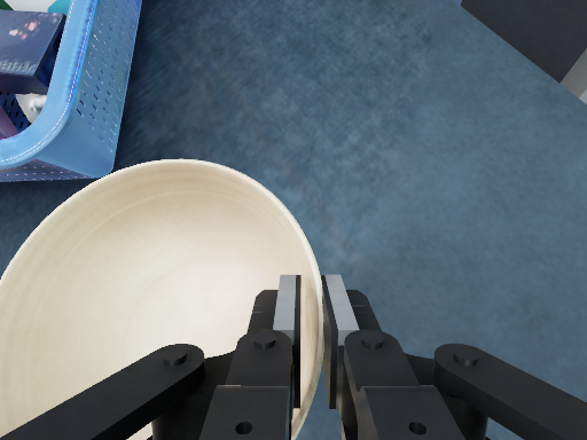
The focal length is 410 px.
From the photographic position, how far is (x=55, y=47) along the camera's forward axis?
0.308m

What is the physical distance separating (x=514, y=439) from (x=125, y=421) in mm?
248

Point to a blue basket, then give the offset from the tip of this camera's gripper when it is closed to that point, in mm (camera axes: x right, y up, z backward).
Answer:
(34, 149), offset (-145, 67, -92)

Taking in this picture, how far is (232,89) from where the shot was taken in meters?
0.341

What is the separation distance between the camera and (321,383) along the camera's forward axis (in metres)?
0.261

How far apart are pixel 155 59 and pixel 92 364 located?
0.286 metres

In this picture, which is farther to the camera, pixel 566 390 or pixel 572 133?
pixel 572 133

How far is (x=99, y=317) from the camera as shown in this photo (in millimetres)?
172

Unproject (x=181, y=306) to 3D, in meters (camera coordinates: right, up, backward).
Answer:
(-0.049, -0.038, -0.179)

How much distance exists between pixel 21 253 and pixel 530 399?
16.0cm

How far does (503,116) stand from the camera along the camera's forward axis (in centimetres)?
29.9

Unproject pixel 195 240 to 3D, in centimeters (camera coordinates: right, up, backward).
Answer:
(-4.3, -0.9, -17.9)

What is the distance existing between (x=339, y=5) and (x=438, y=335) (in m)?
0.280

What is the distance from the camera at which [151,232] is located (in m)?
0.175

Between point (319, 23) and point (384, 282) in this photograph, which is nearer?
point (384, 282)

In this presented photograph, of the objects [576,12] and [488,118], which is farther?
[576,12]

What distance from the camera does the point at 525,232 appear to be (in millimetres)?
271

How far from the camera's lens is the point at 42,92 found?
0.323m
